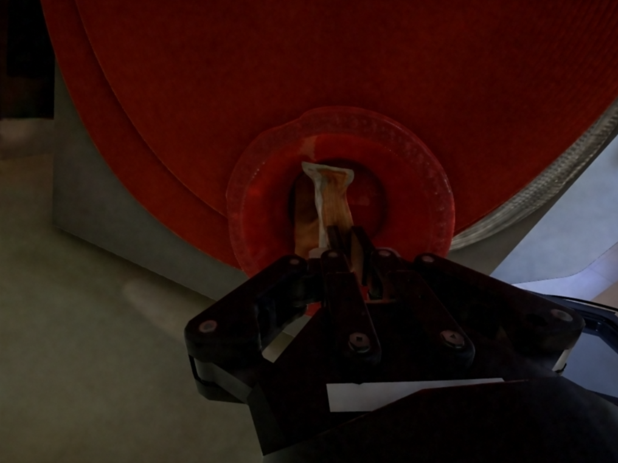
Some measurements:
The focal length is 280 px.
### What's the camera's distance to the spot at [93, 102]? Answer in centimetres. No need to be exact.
It's roughly 22 centimetres from the lens.

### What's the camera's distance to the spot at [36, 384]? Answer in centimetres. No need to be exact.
It's roughly 20 centimetres from the lens.

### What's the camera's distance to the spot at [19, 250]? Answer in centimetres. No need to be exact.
It's roughly 28 centimetres from the lens.

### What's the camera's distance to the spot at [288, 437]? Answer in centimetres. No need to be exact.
It's roughly 6 centimetres from the lens.

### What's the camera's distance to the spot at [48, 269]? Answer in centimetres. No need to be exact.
It's roughly 28 centimetres from the lens.

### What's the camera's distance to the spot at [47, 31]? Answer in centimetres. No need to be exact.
It's roughly 32 centimetres from the lens.

